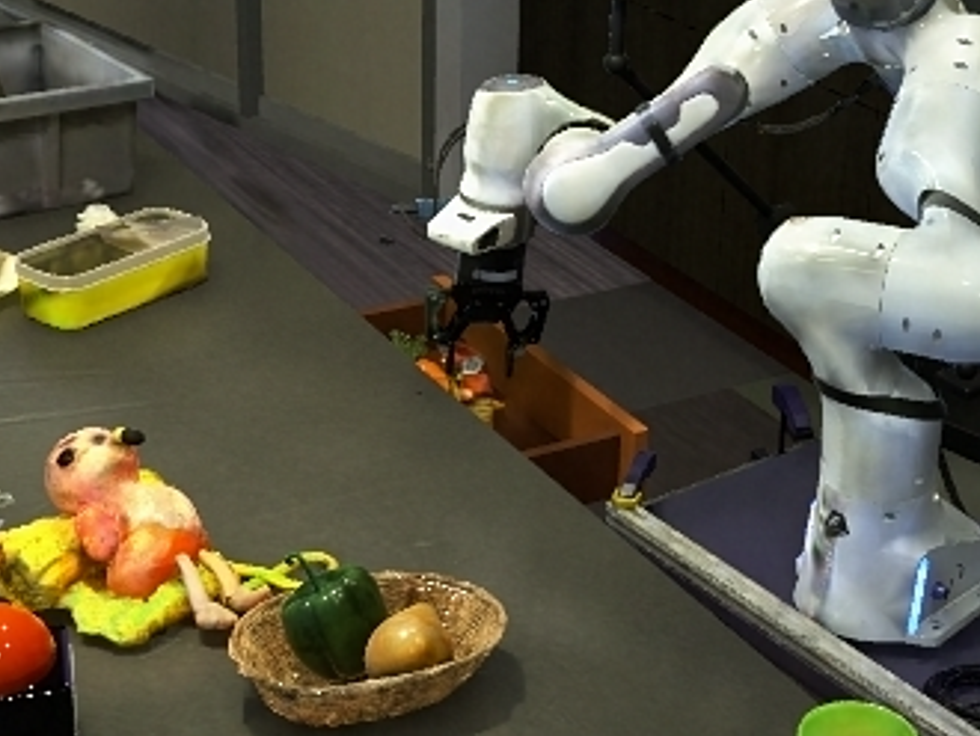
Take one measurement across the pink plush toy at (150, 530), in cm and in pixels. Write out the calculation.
Real span ≈ 8.8 cm
Edge pixels: (107, 566), (189, 500)
Span in the image = √((189 − 107)² + (566 − 500)²) = 105 px
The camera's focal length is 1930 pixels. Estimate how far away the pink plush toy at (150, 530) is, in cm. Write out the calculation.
Depth = focal length × real span ÷ span in the image = 1930 × 8.8 ÷ 105 = 161.8 cm
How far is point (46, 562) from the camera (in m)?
1.639
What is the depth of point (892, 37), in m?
1.869
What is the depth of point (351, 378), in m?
2.120
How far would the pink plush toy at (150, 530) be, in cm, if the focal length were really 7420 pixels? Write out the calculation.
Depth = focal length × real span ÷ span in the image = 7420 × 8.8 ÷ 105 = 621.9 cm
